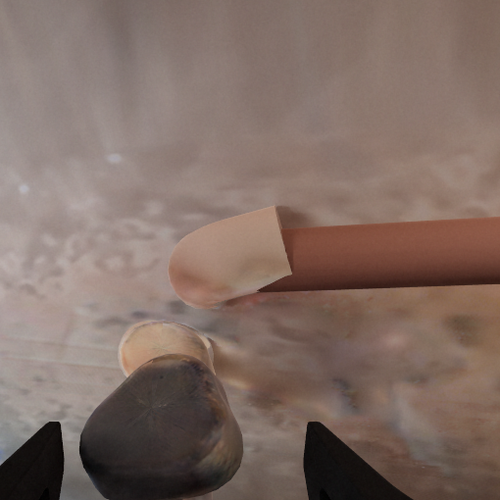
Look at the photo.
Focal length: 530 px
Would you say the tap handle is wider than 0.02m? Yes.
